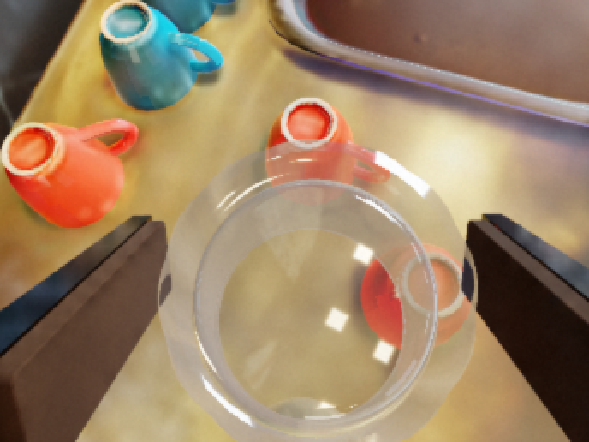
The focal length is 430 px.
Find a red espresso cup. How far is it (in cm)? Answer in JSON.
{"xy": [74, 173], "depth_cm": 26.0}
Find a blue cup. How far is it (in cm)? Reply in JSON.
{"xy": [160, 64], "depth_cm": 28.9}
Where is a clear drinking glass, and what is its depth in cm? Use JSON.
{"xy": [295, 329], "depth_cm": 7.5}
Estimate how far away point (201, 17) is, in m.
0.34
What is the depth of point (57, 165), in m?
0.25
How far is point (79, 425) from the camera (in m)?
0.05
